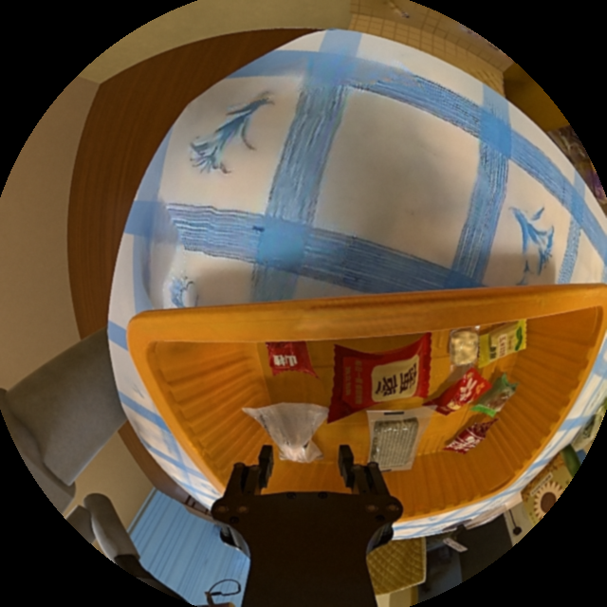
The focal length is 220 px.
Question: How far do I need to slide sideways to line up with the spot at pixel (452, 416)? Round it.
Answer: right: 13 cm

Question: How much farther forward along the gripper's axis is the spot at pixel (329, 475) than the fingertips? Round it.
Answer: 4 cm

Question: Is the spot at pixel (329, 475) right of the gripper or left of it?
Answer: right

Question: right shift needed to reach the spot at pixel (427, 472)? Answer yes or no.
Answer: yes

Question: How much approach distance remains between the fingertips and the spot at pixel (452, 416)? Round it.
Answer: 1 cm

